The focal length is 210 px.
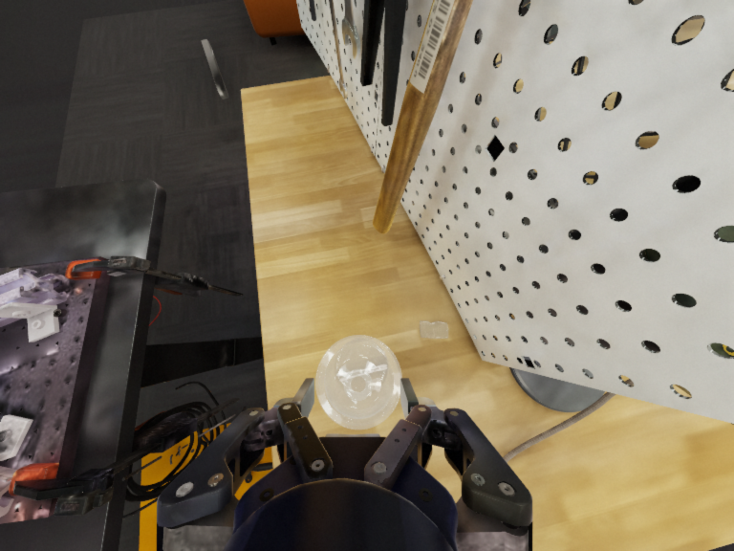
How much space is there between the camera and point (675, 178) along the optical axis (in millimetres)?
95

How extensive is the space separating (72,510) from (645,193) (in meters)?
0.517

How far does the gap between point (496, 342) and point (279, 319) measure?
0.315 m

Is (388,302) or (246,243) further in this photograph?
(246,243)

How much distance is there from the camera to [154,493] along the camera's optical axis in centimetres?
31.8

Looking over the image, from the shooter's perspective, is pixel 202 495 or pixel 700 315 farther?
pixel 700 315

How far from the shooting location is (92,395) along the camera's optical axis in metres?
0.280

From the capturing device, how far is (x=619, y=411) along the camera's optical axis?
31.1 centimetres

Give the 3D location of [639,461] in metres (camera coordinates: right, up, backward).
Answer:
(0.379, -0.258, -0.296)

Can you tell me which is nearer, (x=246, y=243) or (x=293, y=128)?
(x=293, y=128)

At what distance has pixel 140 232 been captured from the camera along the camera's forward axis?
33.9 cm

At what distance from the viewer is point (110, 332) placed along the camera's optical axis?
0.986ft

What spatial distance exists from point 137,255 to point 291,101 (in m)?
0.410

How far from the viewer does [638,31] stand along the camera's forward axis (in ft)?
0.293

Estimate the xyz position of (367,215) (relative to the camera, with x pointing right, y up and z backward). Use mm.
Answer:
(1, 109, -388)

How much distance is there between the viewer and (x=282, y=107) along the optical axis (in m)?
0.450

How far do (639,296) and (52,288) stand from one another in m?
0.592
